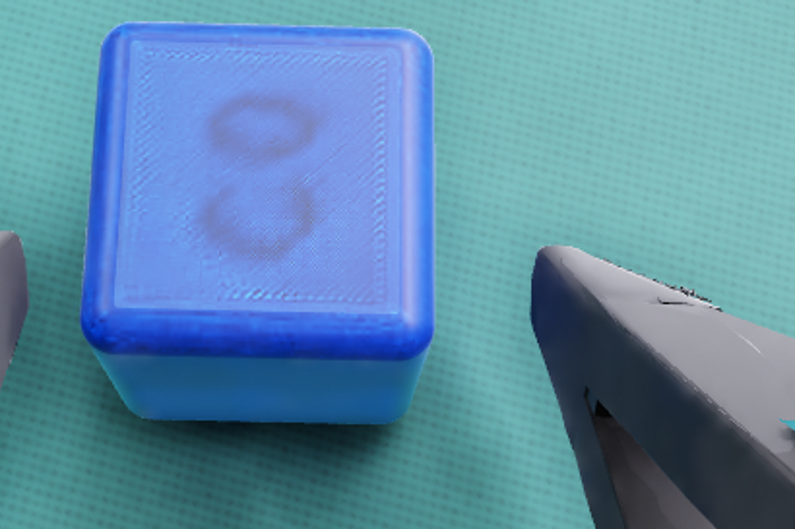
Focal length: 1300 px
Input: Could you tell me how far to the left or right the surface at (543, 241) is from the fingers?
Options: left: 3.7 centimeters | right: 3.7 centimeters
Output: right: 3.7 centimeters
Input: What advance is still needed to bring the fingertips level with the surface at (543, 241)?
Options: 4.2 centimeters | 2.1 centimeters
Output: 2.1 centimeters
